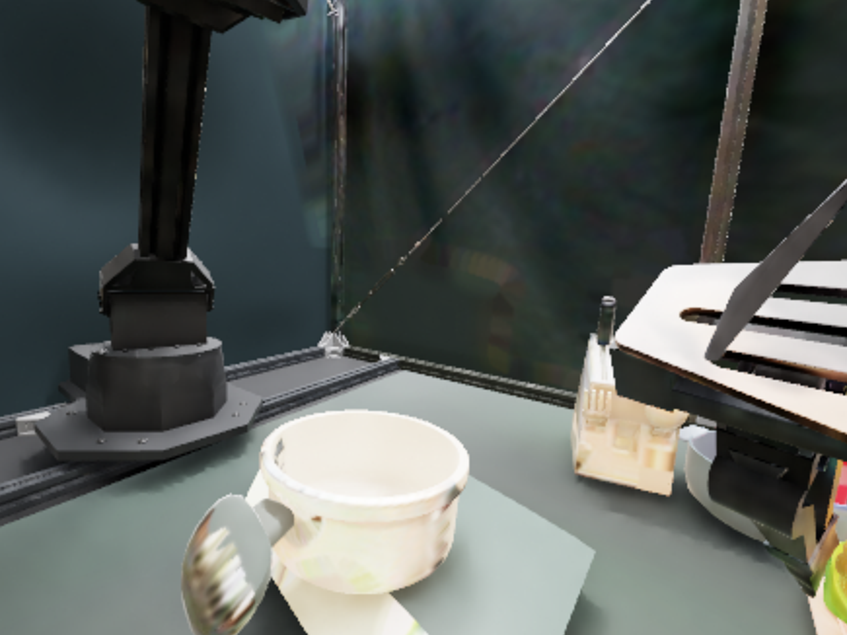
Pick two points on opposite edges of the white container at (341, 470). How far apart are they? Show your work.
Actual span ≈ 14.4 cm
Edges: (185, 555), (468, 465)
Apparent span = √((468 - 185)² + (555 - 465)²) = 297 px
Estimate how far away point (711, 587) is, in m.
0.256
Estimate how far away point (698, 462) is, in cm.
32.5
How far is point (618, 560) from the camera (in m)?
0.277
